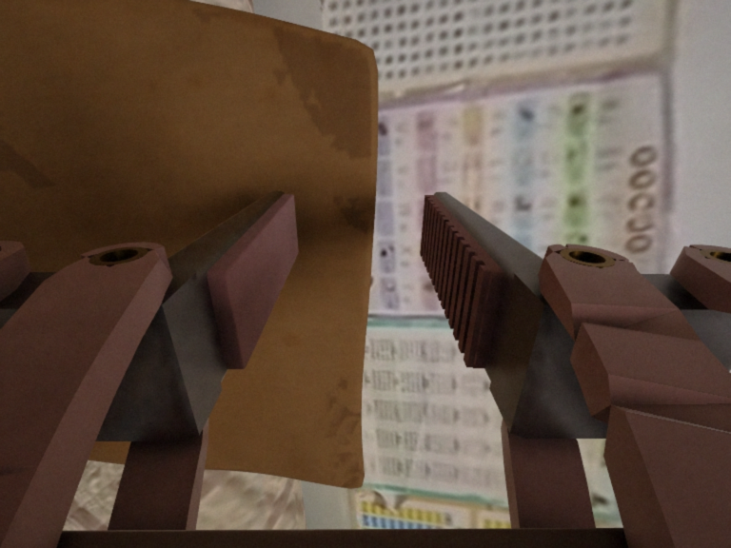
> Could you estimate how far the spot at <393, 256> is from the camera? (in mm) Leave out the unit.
583
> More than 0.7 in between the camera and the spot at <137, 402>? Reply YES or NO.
YES.
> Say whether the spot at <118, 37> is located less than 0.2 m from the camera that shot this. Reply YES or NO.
YES.
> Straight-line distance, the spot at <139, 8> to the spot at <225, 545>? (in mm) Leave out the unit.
140
